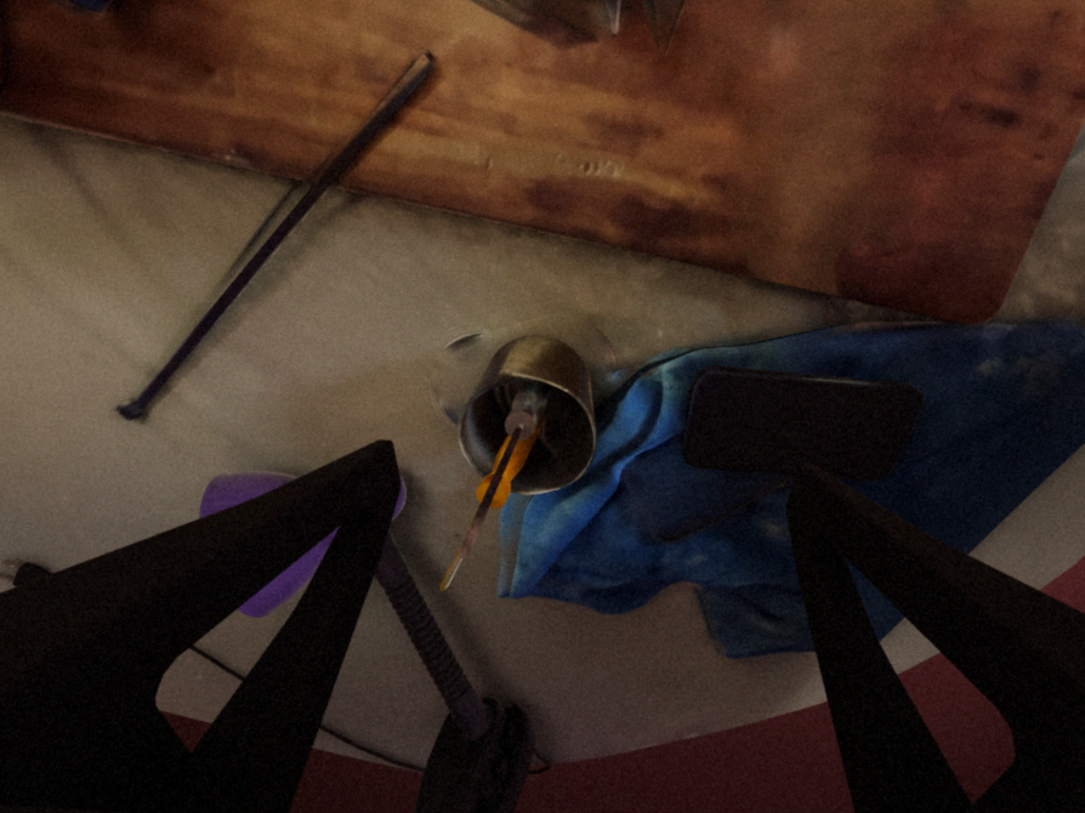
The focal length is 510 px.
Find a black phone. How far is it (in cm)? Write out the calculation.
Location: (799, 425)
Opposite edges: (685, 414), (909, 435)
Span in pixels = √((909 - 685)² + (435 - 414)²) = 225 px
True span ≈ 15.8 cm
Depth = focal length · true span / span in pixels = 510 · 15.8 / 225 = 35.8 cm
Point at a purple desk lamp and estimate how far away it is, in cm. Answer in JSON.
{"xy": [472, 745], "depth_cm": 41.7}
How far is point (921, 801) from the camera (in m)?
0.079
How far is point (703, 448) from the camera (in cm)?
36.0
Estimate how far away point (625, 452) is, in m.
0.351
